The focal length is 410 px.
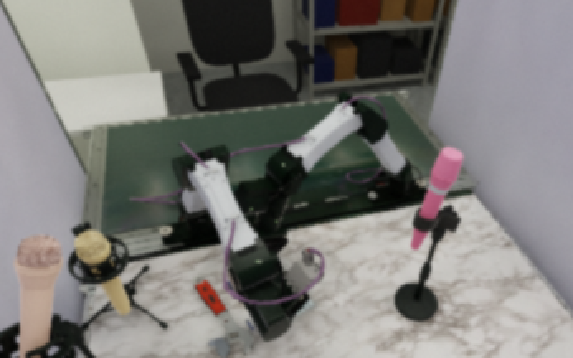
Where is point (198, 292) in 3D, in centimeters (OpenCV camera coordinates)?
(-19.1, 28.9, 102.8)

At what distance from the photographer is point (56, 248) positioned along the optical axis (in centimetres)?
59.9

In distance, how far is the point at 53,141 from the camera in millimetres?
1216

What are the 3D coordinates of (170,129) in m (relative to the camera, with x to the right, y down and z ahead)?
(-0.377, -0.158, 1.601)

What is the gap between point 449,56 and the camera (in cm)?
137.5

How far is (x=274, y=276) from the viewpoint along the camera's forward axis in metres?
0.765

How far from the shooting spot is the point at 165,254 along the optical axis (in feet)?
3.831

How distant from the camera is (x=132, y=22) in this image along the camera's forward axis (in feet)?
6.901

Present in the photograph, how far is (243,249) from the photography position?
2.394 ft

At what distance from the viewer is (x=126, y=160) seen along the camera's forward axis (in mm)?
1466
